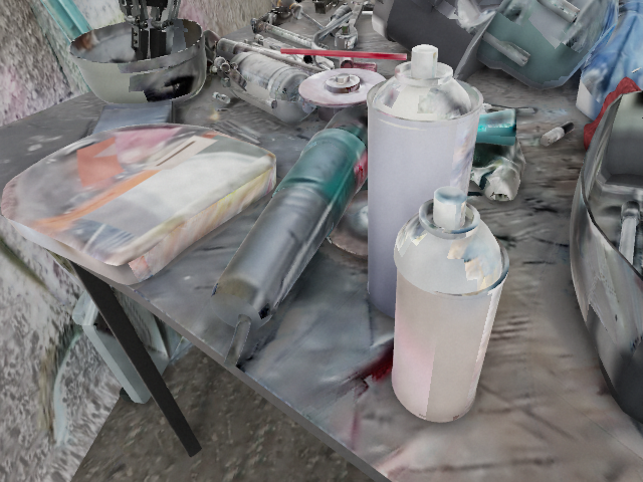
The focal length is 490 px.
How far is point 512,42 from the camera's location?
0.593 metres

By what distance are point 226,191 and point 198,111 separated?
10.53 inches

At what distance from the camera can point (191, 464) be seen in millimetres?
1085

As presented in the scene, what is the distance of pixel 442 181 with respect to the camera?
0.932 ft

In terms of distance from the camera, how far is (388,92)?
0.272 m

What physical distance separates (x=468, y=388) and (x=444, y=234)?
0.368ft

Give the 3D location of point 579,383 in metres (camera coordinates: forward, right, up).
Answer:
(0.314, 0.166, -0.091)

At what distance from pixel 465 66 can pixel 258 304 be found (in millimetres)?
475

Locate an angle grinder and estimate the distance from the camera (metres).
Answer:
[264,254], 0.353 metres

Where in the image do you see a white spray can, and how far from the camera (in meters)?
[449, 247], 0.219 meters

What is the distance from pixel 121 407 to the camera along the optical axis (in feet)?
3.996

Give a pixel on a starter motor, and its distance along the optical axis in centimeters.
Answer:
(256, 82), 61.4 centimeters

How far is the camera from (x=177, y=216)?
0.431 metres

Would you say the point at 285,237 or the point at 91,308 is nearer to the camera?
the point at 285,237

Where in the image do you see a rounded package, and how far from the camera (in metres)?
(61, 201), 0.487 metres

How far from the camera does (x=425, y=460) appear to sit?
0.922ft

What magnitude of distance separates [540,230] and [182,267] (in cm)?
31.9

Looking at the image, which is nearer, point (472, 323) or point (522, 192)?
point (472, 323)

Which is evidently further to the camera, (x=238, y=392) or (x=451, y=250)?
(x=238, y=392)

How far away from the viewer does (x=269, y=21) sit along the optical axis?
911 mm

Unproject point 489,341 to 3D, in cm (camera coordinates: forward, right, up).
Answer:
(34.4, 11.9, -7.1)
